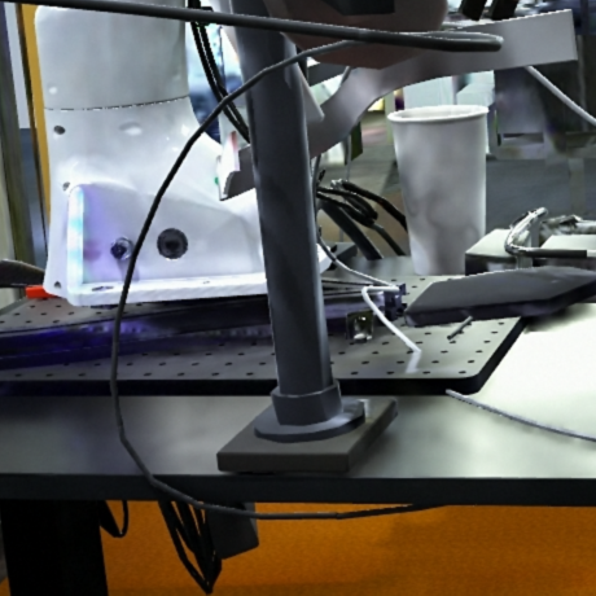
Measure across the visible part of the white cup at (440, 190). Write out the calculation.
Actual size ≈ 7.5 cm
Opposite edges: (401, 190), (485, 190)
Apparent size = 485 − 401 = 84 px
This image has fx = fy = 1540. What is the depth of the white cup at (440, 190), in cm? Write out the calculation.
Distance = focal length × actual size / apparent size = 1540 × 7.5 / 84 = 137.5 cm
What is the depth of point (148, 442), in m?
0.978
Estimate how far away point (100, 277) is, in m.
1.150
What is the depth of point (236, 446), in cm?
91.1
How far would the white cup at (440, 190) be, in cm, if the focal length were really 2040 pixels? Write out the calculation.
Distance = focal length × actual size / apparent size = 2040 × 7.5 / 84 = 182.1 cm
